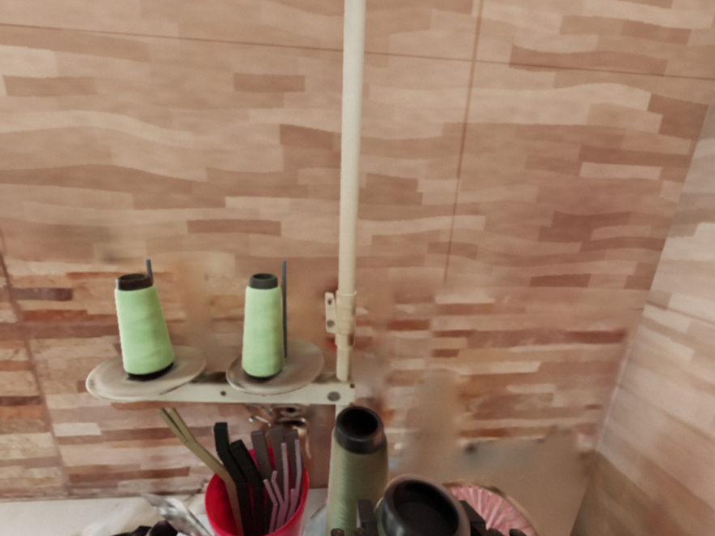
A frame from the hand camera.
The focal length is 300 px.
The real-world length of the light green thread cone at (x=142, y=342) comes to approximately 119 mm.
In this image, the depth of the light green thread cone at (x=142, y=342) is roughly 329 mm.
